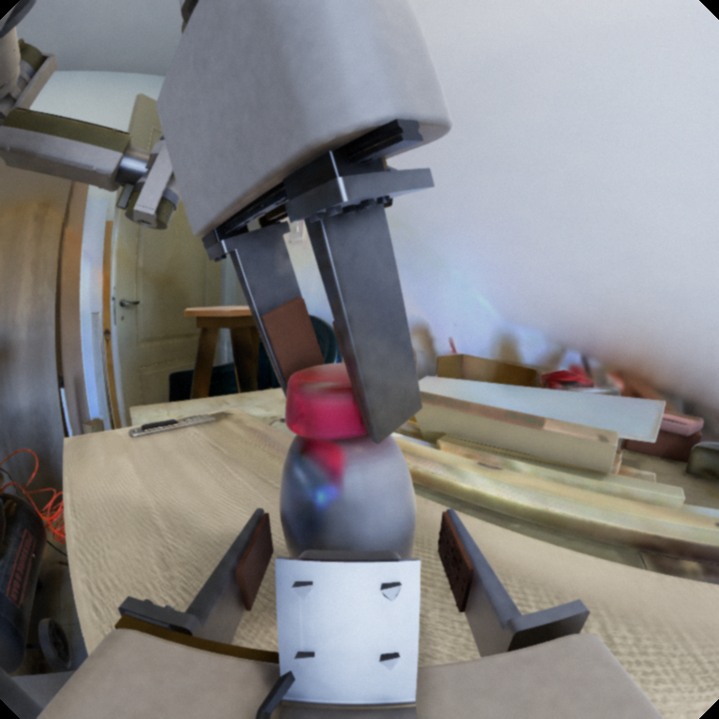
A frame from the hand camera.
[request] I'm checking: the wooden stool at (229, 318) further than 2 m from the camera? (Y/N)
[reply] N
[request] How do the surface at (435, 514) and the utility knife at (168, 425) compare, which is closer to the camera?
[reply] The surface at (435, 514)
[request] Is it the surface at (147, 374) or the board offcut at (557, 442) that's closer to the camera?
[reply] The board offcut at (557, 442)
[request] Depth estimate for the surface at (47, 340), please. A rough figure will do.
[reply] 1.18 m
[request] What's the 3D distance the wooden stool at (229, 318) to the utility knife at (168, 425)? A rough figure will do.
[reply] 0.44 m
